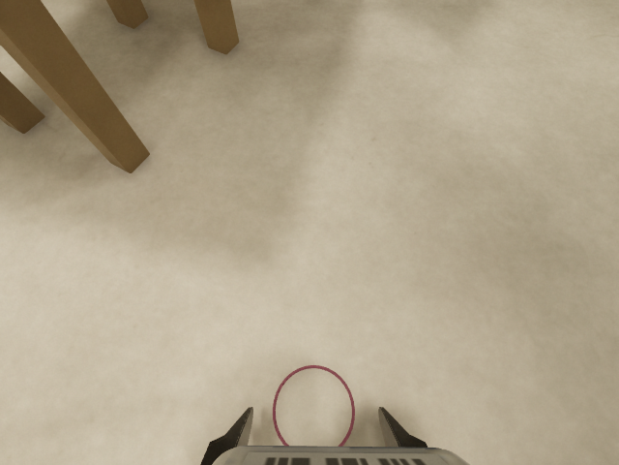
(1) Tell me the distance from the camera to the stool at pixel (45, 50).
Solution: It's roughly 0.164 m from the lens.
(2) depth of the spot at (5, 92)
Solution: It's roughly 0.244 m from the lens.
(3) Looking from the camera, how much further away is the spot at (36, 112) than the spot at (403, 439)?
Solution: Roughly 0.137 m.
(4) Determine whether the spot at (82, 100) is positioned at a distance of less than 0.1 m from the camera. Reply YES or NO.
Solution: NO.
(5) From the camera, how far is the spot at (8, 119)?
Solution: Roughly 0.254 m.
